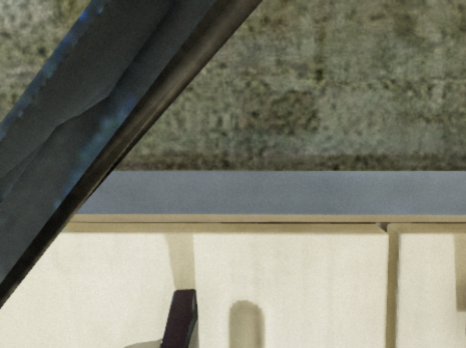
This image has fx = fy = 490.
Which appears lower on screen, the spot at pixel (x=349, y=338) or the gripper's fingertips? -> The spot at pixel (x=349, y=338).
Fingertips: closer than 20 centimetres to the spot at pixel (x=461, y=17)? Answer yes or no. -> No.
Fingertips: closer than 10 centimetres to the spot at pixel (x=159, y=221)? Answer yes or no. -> Yes.
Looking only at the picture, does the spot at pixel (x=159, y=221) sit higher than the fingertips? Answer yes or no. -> Yes.
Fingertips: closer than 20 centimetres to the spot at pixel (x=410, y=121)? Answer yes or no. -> No.
